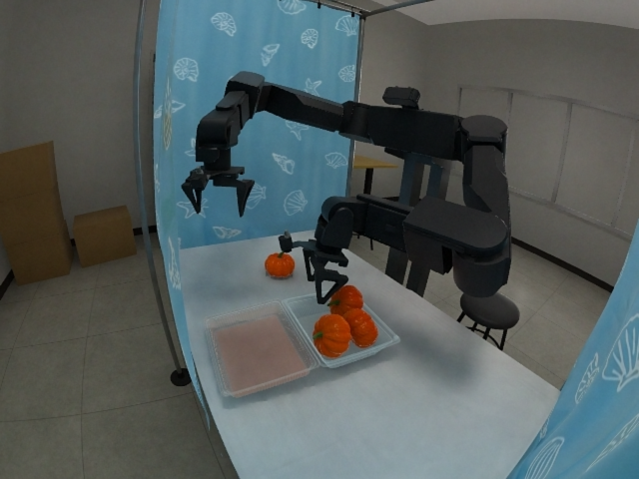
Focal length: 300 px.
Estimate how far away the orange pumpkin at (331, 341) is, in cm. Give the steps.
Real size ≈ 8.7 cm
Edges: (331, 314), (331, 358)
Size in pixels = 358 - 314 = 44 px
Distance from the camera = focal length × real size / size in pixels = 300 × 8.7 / 44 = 59.3 cm
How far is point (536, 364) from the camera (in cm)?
142.5
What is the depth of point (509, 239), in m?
0.39
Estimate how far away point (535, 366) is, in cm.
141.0
